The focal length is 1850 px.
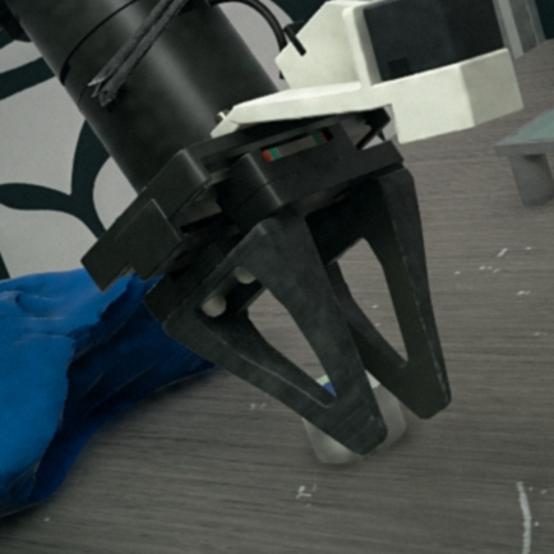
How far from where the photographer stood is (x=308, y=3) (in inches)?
50.69

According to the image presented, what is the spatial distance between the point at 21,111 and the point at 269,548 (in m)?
0.49

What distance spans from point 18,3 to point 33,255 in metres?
0.54

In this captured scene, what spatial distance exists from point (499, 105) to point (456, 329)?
0.34 meters

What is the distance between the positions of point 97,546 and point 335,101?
300mm

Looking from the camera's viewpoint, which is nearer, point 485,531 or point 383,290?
point 485,531

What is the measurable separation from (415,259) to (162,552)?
0.21m

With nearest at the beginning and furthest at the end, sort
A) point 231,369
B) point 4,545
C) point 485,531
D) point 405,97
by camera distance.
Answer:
point 405,97 → point 231,369 → point 485,531 → point 4,545

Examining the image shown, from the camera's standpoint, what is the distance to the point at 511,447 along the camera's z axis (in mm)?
723

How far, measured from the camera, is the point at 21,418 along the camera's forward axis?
83.5 cm

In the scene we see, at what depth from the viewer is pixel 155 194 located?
55.3 centimetres

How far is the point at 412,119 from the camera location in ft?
1.73

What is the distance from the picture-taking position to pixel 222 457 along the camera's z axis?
818 millimetres

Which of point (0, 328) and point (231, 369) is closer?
point (231, 369)

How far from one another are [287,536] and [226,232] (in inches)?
7.28

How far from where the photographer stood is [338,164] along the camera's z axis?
1.887ft

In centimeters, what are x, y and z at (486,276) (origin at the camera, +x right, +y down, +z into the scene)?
(10.5, 0.0, 91.9)

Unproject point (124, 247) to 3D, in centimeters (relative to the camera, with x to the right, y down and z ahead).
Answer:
(-4.7, -0.9, 56.6)

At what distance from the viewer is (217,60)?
0.58 m

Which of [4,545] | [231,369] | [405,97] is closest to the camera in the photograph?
[405,97]

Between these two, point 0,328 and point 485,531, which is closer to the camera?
point 485,531

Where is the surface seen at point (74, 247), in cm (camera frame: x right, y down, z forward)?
(-12.6, -1.9, 115.4)

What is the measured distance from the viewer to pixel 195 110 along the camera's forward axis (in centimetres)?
57.4
